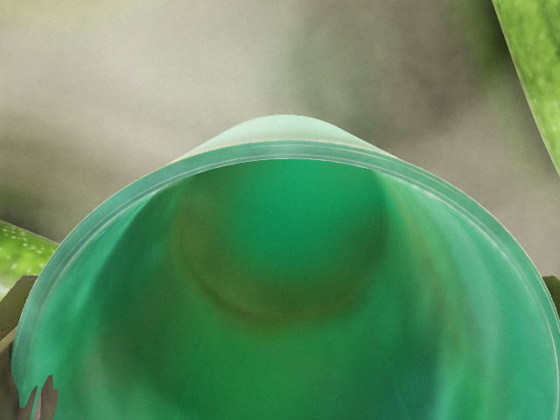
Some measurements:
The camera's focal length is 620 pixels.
Taking depth into account, point <315, 255> and point <267, 52> are 6.0cm apart.
Relative to the camera, point <430, 309> sits at a depth of 12.8cm.
Measured from the camera, the closer of point <267, 52> and point <551, 314> is point <551, 314>.
Point <430, 309> lies at a distance from point <359, 168> of about 4.5cm.
distance from point <551, 314> to point <370, 43> is roughly 11.6cm
